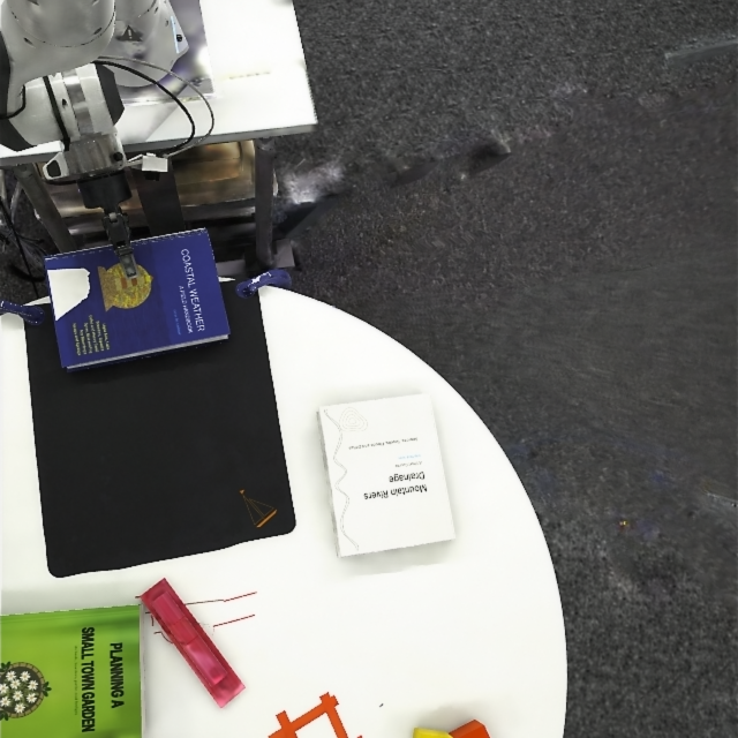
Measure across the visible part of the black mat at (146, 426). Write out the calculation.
Physical size ≈ 37.5 cm
Edges: (34, 443), (277, 408)
Size in the image = √((277 - 34)² + (443 - 408)²) = 246 px
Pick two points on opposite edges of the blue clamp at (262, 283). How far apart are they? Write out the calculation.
Physical size ≈ 9.4 cm
Edges: (235, 288), (290, 278)
Size in the image = √((290 - 235)² + (288 - 278)²) = 56 px
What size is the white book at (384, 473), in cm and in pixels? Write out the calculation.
Physical size ≈ 23.5 cm
Edges: (373, 400), (396, 548)
Size in the image = √((396 - 373)² + (548 - 400)²) = 150 px
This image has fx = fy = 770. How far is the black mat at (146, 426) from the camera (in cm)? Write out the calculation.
Distance = focal length · physical size / size in the image = 770 · 37.5 / 246 = 117.4 cm
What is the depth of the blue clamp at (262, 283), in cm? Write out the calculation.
Distance = focal length · physical size / size in the image = 770 · 9.4 / 56 = 129.2 cm
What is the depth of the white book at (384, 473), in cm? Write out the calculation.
Distance = focal length · physical size / size in the image = 770 · 23.5 / 150 = 120.6 cm
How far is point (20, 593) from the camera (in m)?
1.129
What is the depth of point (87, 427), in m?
1.202
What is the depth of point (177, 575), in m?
1.166
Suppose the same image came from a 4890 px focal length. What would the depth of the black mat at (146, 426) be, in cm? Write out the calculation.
Distance = focal length · physical size / size in the image = 4890 · 37.5 / 246 = 745.4 cm
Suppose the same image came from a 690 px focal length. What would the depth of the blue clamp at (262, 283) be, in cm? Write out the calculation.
Distance = focal length · physical size / size in the image = 690 · 9.4 / 56 = 115.8 cm
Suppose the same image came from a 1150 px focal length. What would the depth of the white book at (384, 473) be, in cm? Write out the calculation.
Distance = focal length · physical size / size in the image = 1150 · 23.5 / 150 = 180.2 cm
